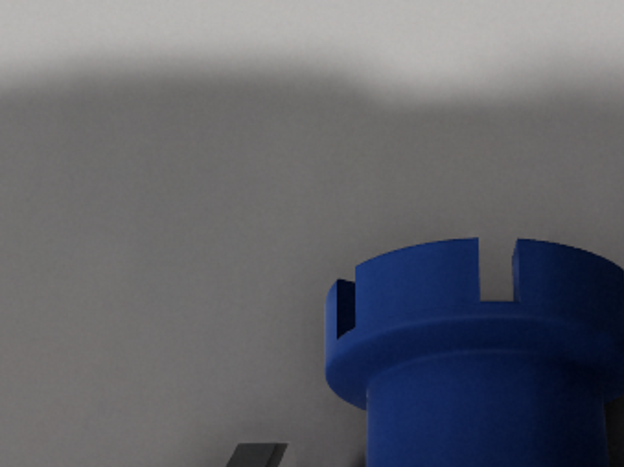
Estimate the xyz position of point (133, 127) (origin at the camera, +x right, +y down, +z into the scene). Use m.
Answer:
(-0.029, -0.018, 0.193)

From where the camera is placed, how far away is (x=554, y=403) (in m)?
0.13

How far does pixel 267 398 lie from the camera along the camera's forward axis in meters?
0.17

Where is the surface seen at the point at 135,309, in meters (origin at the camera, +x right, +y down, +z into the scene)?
(-0.027, 0.011, 0.181)

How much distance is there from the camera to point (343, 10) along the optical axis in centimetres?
19.5

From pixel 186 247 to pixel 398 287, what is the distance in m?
0.06

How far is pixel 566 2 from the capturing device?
190mm

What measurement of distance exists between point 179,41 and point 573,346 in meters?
0.10

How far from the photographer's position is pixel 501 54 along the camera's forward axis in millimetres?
188

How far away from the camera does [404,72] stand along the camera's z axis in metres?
0.19

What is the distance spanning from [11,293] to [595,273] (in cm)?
9.4

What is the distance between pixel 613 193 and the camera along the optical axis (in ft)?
0.58

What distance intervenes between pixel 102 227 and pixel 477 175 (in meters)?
0.06

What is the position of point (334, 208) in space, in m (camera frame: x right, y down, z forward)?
(0.004, -0.004, 0.183)

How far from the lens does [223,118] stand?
0.19 meters

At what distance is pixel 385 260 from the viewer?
0.14 m
